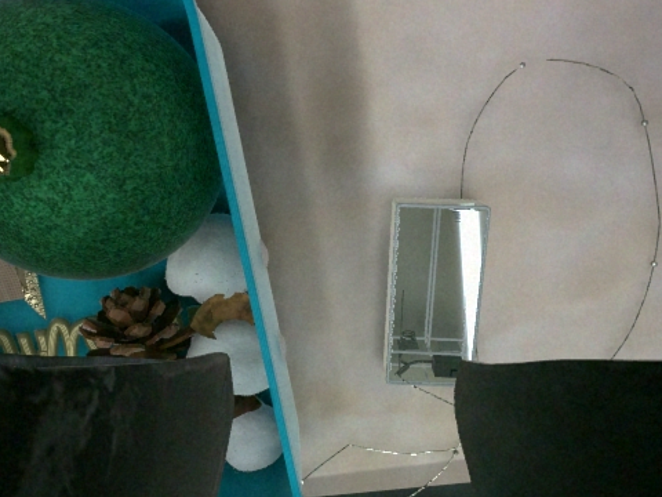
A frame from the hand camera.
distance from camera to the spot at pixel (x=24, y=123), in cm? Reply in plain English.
From where the picture was taken, the spot at pixel (x=24, y=123) is about 10 cm away.
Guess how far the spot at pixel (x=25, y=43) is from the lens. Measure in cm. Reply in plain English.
In this image, the depth of the spot at pixel (x=25, y=43) is roughly 10 cm.
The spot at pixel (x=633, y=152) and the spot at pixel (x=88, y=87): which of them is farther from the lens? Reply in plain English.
Comparing how far the spot at pixel (x=633, y=152) and the spot at pixel (x=88, y=87) are from the camera, the farther is the spot at pixel (x=633, y=152).
